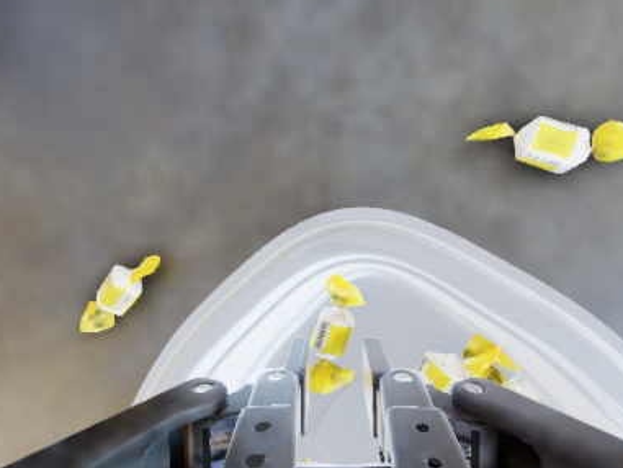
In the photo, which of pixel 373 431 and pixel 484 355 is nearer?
pixel 373 431

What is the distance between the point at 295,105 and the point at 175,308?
0.116m

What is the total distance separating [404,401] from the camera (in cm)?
7.4

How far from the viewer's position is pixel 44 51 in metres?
0.186

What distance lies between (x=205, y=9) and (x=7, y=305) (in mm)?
193

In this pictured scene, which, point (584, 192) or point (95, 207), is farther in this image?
point (95, 207)

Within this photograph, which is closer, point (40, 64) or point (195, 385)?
point (195, 385)

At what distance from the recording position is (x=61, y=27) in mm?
183

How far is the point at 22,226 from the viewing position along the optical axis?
19.0 centimetres

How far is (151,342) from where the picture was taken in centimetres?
17.0

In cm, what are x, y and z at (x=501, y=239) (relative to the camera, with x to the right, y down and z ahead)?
(8.1, 0.3, 13.1)

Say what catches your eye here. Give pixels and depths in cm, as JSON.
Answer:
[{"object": "sweet", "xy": [340, 326], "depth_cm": 13.3}]

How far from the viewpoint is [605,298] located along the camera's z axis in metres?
0.121

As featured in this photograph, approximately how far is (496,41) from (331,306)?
5.13 inches

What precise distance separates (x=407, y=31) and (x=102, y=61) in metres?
0.151

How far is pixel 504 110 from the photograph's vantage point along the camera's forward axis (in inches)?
5.18

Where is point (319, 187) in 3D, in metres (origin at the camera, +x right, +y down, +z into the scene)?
(0.005, -0.020, 0.150)

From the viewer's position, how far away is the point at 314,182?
150 millimetres
